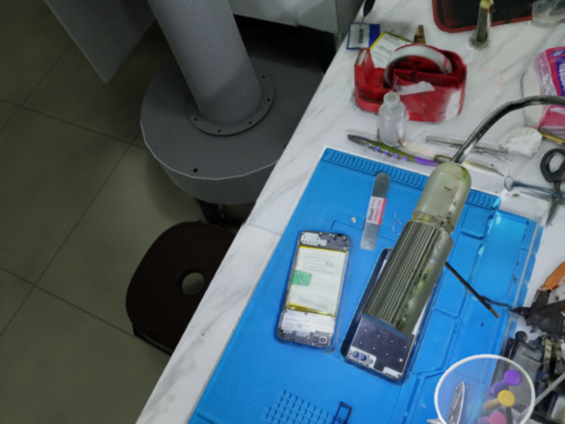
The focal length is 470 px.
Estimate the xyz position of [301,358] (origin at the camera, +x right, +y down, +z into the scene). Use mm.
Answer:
(23, 180, 584)

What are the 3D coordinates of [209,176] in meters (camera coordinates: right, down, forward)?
(-0.190, -0.093, 1.233)

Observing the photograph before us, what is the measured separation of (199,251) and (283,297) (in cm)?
44.9

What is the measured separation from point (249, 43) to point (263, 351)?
1.078 m

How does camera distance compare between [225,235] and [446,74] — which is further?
[225,235]

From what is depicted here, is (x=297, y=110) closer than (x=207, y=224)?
No

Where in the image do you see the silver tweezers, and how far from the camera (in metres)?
(484, 148), 0.666 metres

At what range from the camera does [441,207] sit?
15.63 inches

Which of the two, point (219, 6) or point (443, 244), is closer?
point (443, 244)

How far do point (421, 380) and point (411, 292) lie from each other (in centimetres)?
21.7

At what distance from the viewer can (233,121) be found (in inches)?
50.38

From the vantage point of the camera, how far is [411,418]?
530 mm

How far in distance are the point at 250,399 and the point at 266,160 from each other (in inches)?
29.16

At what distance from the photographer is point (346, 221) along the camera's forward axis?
0.657 meters

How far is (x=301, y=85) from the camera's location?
1.314m

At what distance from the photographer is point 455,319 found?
1.872 feet

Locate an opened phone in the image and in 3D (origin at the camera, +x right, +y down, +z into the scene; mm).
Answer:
(314, 271), at (42, 79, 622)

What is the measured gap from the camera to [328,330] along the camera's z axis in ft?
1.916

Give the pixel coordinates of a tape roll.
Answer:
(407, 59)

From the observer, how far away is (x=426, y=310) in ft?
1.882
